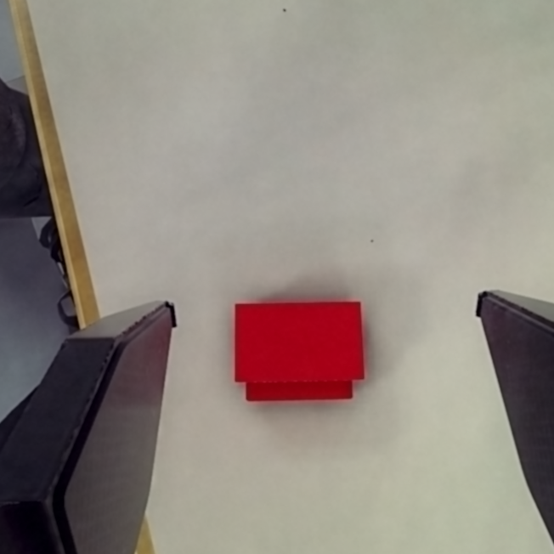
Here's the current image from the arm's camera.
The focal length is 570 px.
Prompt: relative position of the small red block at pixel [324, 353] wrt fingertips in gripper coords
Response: right 0.3 cm, down 2.5 cm, forward 2.3 cm

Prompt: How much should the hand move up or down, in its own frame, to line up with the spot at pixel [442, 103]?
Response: up 2.1 cm

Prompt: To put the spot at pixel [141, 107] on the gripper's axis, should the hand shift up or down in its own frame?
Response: up

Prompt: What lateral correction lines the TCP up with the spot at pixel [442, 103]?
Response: right 4.0 cm

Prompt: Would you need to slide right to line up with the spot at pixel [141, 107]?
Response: no

